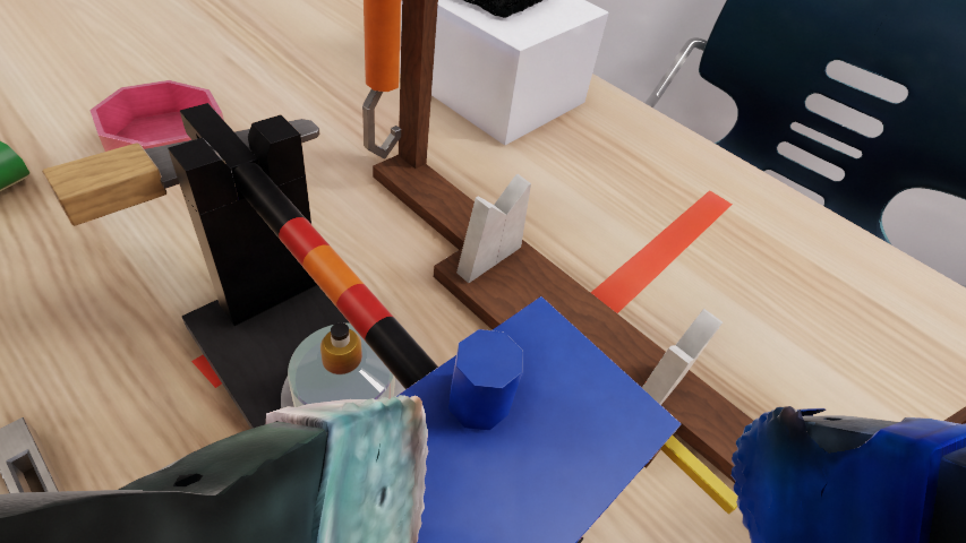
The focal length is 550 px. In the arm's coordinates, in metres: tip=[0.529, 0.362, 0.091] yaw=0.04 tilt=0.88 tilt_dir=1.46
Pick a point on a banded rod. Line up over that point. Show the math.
Banded rod: pixel (293, 227)
Spot straight below the gripper: (517, 540)
Gap right in the image ≈ -0.080 m
Gap up in the image ≈ 0.103 m
Image right, in the arm's axes = (cos(yaw), sin(yaw)) = (cos(0.04), sin(0.04)) = (0.999, 0.040)
Image up, in the arm's axes = (-sin(yaw), cos(yaw)) = (-0.040, 0.999)
Move = gap right × image right + gap up × image up = -0.080 × (0.999, 0.040) + 0.103 × (-0.040, 0.999) = (-0.084, 0.100) m
Target = tip + move = (0.529, 0.362) + (-0.084, 0.100) = (0.445, 0.462) m
Length of the move = √((-0.084)² + 0.100²) = 0.131 m
Lined up before the move (within 0.02 m)? 0.131 ≥ 0.02, so no
